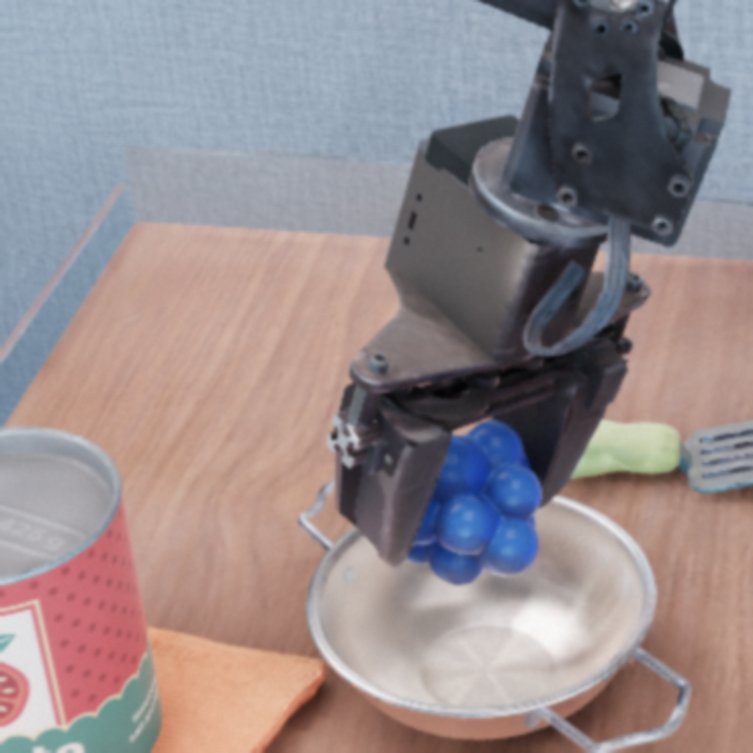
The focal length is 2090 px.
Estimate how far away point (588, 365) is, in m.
0.56
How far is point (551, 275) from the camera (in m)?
0.52
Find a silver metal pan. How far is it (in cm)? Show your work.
Position in the image: (541, 653)
Edges: (307, 604), (648, 629)
Size in pixels = √((648 - 307)² + (629 - 604)²) = 342 px
Actual size ≈ 9.6 cm
Depth = focal length × actual size / size in pixels = 2090 × 9.6 / 342 = 58.7 cm
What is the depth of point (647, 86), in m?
0.47
